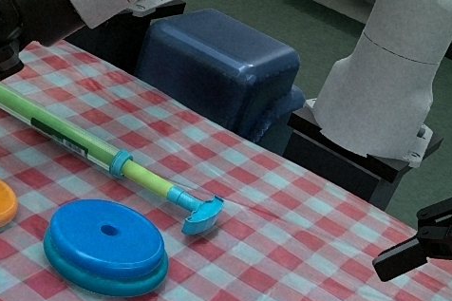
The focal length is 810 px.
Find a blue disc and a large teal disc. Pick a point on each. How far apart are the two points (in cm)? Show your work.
Blue disc: at (117, 236), depth: about 73.7 cm
Large teal disc: at (141, 282), depth: about 71.7 cm
Gap in the image plane: about 4.6 cm
Depth gap = 73.7 - 71.7 = 2.0 cm
Distance = sqrt(gap in the image plane^2 + depth gap^2) = sqrt(4.6^2 + 2.0^2) = 5.0 cm
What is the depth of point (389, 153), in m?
1.103
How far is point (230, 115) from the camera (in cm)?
124.4
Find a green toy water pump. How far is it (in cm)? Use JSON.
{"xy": [41, 114], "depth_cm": 90.2}
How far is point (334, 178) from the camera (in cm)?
112.6
